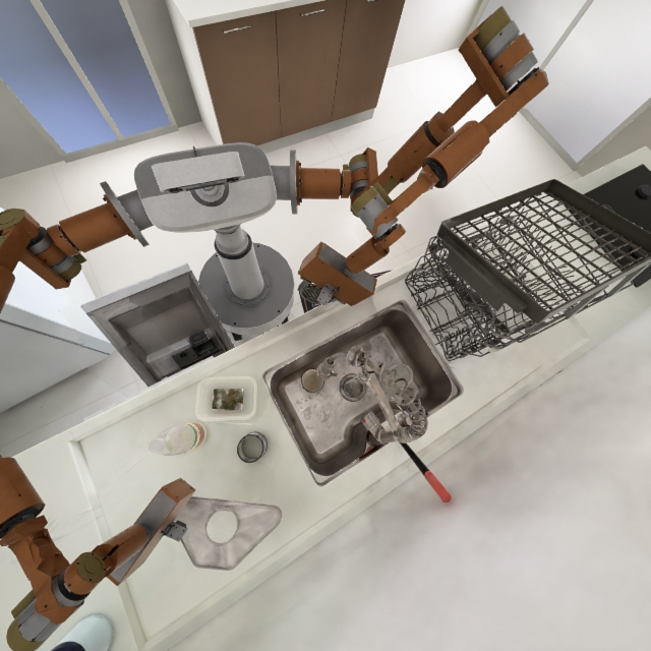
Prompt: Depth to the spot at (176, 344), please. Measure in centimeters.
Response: 141.8 centimeters.

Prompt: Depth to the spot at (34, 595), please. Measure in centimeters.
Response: 38.1 centimeters.

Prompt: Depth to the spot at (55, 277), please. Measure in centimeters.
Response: 69.0 centimeters.

